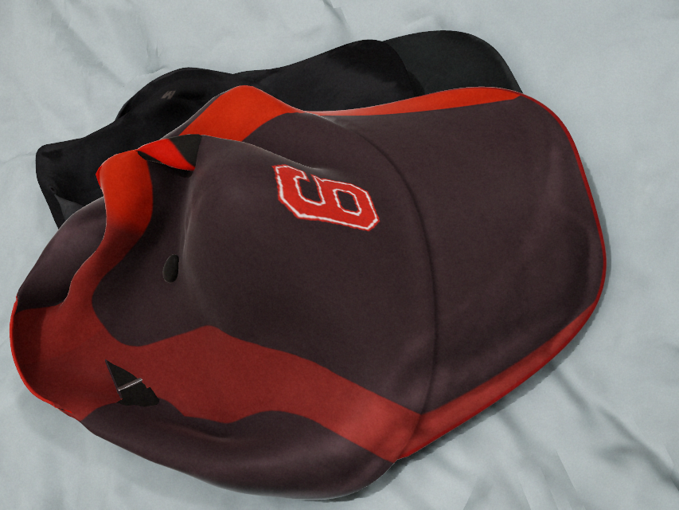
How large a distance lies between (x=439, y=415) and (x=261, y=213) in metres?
0.117

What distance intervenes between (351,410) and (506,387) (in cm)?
7.1

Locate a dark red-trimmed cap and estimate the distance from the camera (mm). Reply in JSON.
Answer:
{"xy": [442, 264], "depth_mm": 290}

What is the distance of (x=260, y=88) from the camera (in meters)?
0.436

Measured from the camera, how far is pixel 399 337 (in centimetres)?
28.2

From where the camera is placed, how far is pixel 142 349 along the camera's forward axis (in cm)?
34.3

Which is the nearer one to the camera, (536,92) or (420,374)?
(420,374)

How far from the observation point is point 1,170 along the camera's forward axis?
1.617 feet

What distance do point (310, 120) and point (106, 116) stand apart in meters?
0.225

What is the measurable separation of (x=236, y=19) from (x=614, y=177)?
0.293 meters

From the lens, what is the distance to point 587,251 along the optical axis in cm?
30.6

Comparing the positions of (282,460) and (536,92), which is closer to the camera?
(282,460)

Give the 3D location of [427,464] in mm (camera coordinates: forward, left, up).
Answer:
(294, -39, -94)

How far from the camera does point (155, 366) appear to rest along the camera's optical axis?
342 millimetres

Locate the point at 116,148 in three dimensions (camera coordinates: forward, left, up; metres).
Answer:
(0.410, 0.141, 0.067)

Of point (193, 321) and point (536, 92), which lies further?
point (536, 92)

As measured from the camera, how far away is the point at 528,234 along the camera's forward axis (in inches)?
11.83

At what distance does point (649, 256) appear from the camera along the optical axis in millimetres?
307
